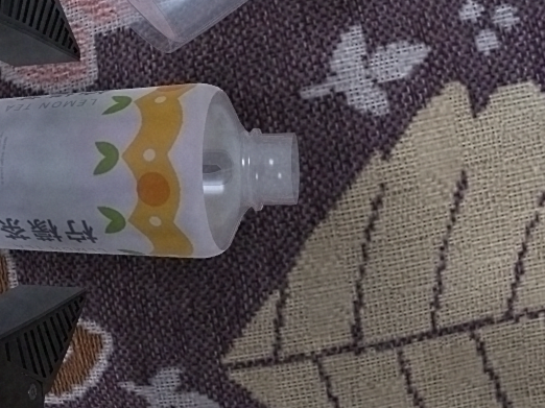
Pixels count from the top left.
<question>I need to point straight at point column 384, row 97. How much left/right, how much up/down? Reply in plain English.</question>
<answer>In its own frame, the gripper should go toward point column 384, row 97 by 126 mm to the right and 32 mm up.</answer>
<question>How far forward until the jaws are level with point column 384, row 97? Reply in plain English.</question>
<answer>In the pointing direction, the distance still to close between the jaws and point column 384, row 97 is 28 mm.</answer>
<question>Would you say the end effector should go up or down, in its camera view, to point directly at point column 366, row 373? Reply in plain English.</question>
<answer>For the jaws to point directly at point column 366, row 373, the camera frame direction is down.</answer>
<question>Estimate how far point column 366, row 373 sits to the left or right of the gripper tips. Reply in plain English.</question>
<answer>With respect to the gripper tips, the lateral displacement of point column 366, row 373 is 121 mm to the right.</answer>
<question>What forward distance along the gripper's pointing direction separates the fingertips from point column 366, row 373? Reply in plain English.</question>
<answer>Along the gripper's pointing direction, point column 366, row 373 lies ahead of the fingertips by 30 mm.</answer>
